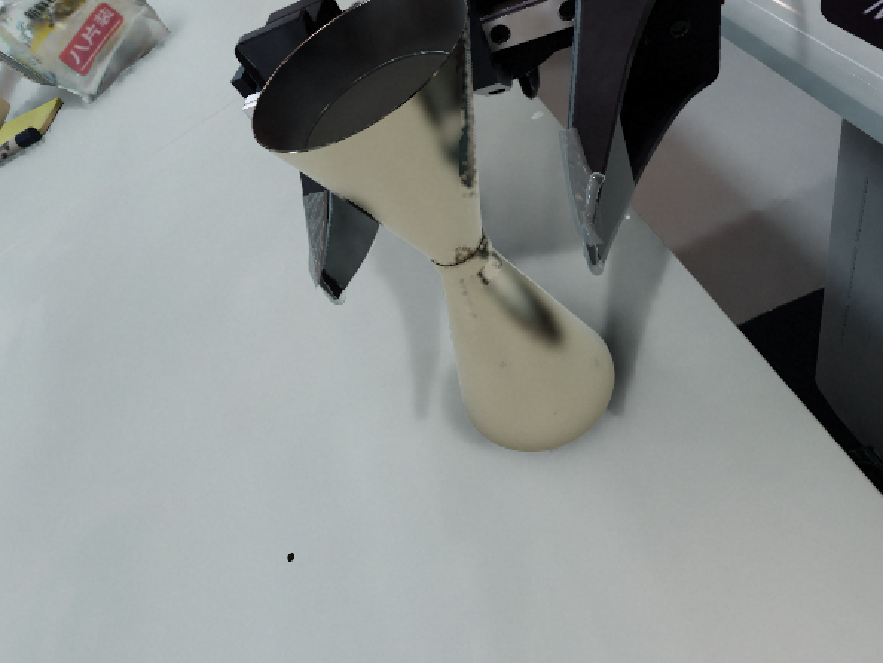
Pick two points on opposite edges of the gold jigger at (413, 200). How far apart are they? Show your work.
Actual size ≈ 12.8 cm
Endpoints: (338, 15), (515, 450)
Size in the image = sqrt((515 - 338)^2 + (450 - 15)^2) = 470 px
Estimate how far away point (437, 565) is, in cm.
16.7
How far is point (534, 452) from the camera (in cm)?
17.2
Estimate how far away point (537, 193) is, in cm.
23.2
